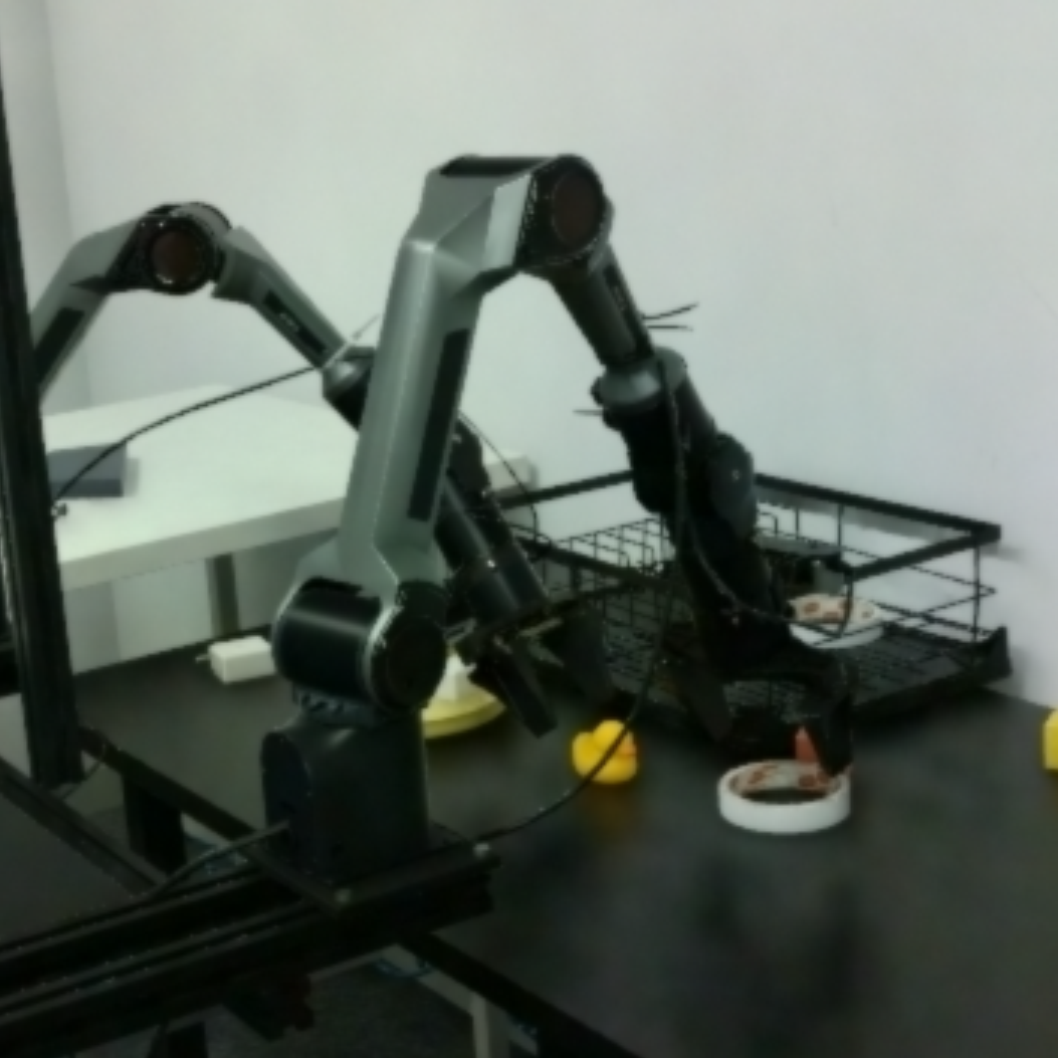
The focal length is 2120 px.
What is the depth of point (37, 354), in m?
1.68
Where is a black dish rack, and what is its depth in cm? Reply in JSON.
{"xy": [932, 667], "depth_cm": 176.4}
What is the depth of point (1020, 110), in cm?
167.1
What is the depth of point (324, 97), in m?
2.57
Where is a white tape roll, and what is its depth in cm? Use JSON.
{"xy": [815, 776], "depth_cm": 155.0}
